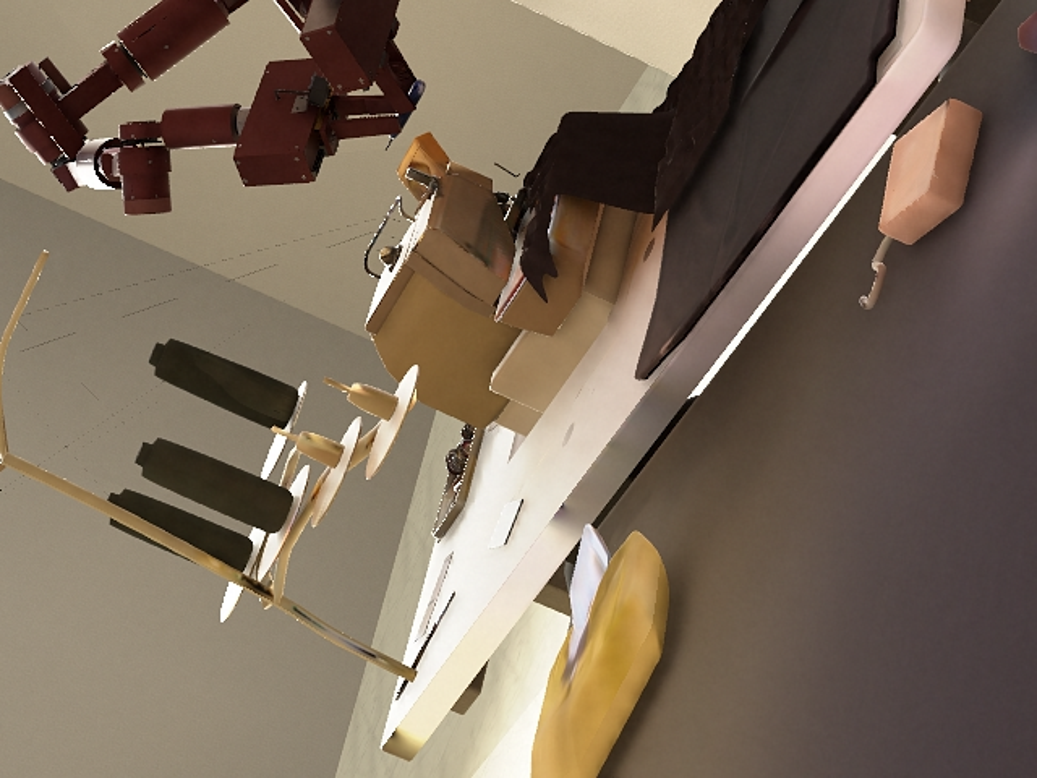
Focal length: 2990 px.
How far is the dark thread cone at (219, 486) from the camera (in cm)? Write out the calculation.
Real span ≈ 16.8 cm
Endpoints: (137, 451), (287, 515)
Span in pixels = sqrt((287 - 137)^2 + (515 - 451)^2) = 163 px
Depth = focal length * real span / span in pixels = 2990 * 16.8 / 163 = 308.2 cm
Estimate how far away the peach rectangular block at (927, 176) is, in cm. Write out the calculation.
Real span ≈ 10.8 cm
Endpoints: (912, 242), (945, 102)
Span in pixels = sqrt((945 - 912)^2 + (242 - 102)^2) = 144 px
Depth = focal length * real span / span in pixels = 2990 * 10.8 / 144 = 224.3 cm
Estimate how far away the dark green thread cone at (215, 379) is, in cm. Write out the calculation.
Real span ≈ 16.8 cm
Endpoints: (152, 352), (292, 412)
Span in pixels = sqrt((292 - 152)^2 + (412 - 352)^2) = 152 px
Depth = focal length * real span / span in pixels = 2990 * 16.8 / 152 = 330.5 cm
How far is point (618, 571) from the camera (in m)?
2.540
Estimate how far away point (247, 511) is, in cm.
309.9
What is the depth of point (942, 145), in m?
2.203
